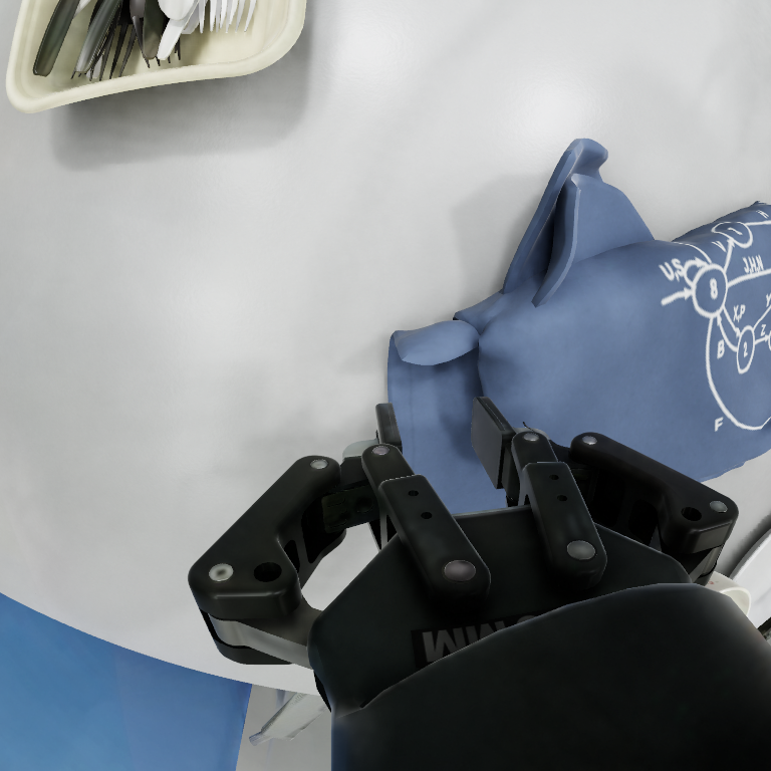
Does the black plastic utensil seen at [155, 10] lie closer than 20 cm to the tips of the claw? True or false? -> false
Find: distance between gripper tips and the black plastic cutlery seen at [45, 56]. (Unit: cm) Number only. -> 25.6
The black plastic fork seen at [88, 48] — how much sideways and how much up or down to line up in cm? -> 16.1 left, then 18.2 up
I want to touch pixel [67, 65]. How should I move, in my own frame in cm? -> 18.5 left, then 18.4 up, then 4.5 forward
fingertips to pixel [430, 392] under 8 cm? True or false? -> true
